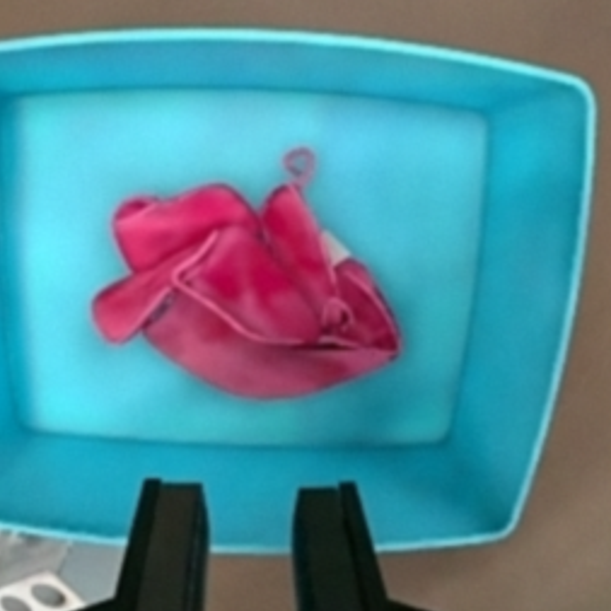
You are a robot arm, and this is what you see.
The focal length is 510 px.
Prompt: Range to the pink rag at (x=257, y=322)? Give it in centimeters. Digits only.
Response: 27.8

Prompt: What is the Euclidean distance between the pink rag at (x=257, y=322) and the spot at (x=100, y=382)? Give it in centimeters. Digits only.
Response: 11.6

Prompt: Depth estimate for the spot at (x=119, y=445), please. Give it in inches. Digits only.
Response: 12.2

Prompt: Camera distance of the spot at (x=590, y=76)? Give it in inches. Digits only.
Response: 11.5

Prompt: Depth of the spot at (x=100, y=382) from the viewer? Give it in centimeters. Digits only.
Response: 30.7

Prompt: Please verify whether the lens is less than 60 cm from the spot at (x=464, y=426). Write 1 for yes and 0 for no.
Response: 1

